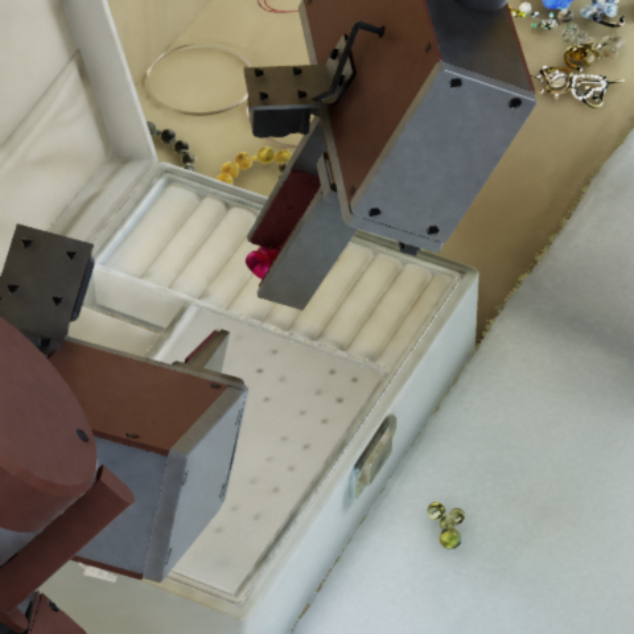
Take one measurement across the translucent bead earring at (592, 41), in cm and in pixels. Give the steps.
True size ≈ 3.1 cm
Opposite edges: (561, 33), (616, 48)
Size in pixels = √((616 − 561)² + (48 − 33)²) = 57 px
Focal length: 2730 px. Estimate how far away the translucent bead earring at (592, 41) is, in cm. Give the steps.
Distance = focal length × true size / size in pixels = 2730 × 3.1 / 57 = 148.5 cm
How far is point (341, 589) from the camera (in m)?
1.184
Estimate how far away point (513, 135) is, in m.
1.069
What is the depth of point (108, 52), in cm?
127.1
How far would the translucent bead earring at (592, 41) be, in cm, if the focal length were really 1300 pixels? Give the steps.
Distance = focal length × true size / size in pixels = 1300 × 3.1 / 57 = 70.7 cm
